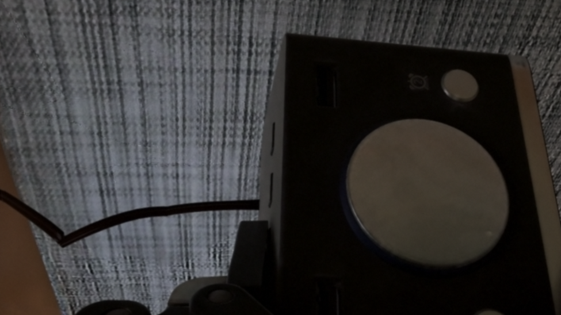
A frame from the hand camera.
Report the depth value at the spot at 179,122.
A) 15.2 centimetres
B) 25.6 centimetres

B

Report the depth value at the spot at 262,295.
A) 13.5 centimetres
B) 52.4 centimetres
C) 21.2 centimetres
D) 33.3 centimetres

A

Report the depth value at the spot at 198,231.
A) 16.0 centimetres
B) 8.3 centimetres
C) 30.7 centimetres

C

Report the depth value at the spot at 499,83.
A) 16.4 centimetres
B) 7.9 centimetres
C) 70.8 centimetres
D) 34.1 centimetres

A

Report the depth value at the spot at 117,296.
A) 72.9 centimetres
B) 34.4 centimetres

B

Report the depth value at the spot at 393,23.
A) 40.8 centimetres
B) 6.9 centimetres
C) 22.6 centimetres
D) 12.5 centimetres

C

